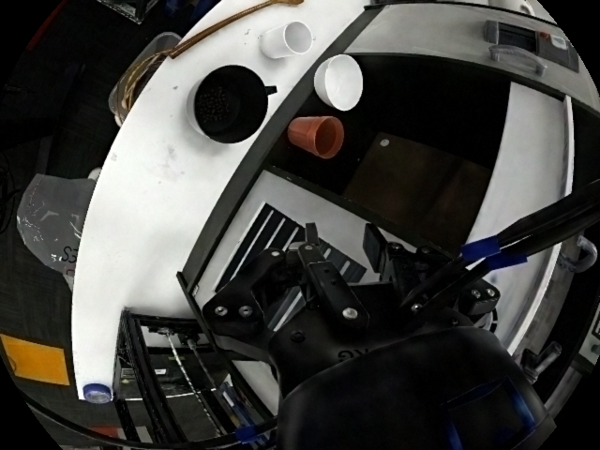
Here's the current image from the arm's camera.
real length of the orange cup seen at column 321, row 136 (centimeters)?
10.2 centimetres.
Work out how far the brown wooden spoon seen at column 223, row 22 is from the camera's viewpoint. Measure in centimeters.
26.6 centimetres.
